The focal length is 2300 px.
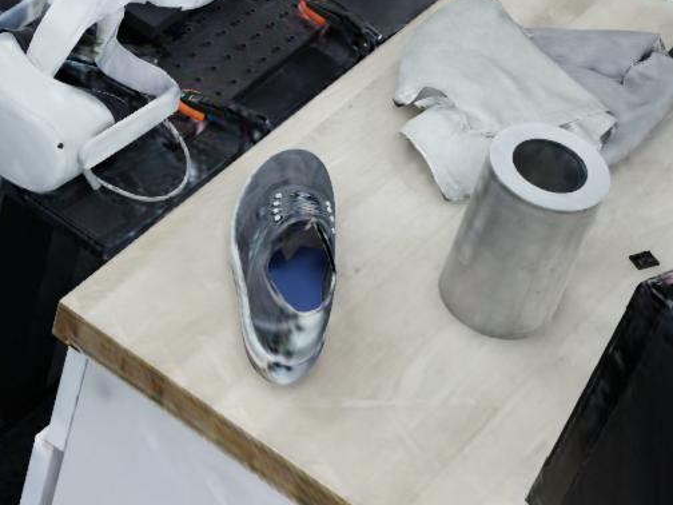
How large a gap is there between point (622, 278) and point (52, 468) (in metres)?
0.518

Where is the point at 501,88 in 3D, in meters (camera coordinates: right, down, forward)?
(0.148, -0.147, 2.063)

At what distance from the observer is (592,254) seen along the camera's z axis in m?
2.001

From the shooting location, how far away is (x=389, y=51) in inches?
83.93

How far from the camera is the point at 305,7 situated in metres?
2.294

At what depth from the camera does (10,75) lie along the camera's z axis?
202.4cm

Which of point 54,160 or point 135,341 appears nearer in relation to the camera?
point 135,341

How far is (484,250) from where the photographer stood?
6.060ft

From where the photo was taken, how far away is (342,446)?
1.775 meters

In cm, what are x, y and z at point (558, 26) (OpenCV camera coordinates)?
(21.6, -22.0, 222.4)

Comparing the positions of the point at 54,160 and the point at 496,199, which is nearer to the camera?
the point at 496,199

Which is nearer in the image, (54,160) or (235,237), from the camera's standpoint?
(235,237)

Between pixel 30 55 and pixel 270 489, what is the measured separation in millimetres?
478

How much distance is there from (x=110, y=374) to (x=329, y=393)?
185 millimetres

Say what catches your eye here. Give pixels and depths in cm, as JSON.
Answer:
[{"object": "grey shoe", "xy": [274, 318], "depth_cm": 177.4}, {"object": "grey metal cylinder", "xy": [520, 194], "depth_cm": 179.6}, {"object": "headset", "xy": [67, 122], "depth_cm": 201.0}]

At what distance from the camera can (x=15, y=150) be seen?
6.616ft

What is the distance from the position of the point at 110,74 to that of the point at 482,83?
349 millimetres

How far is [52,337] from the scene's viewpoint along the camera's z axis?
8.767ft
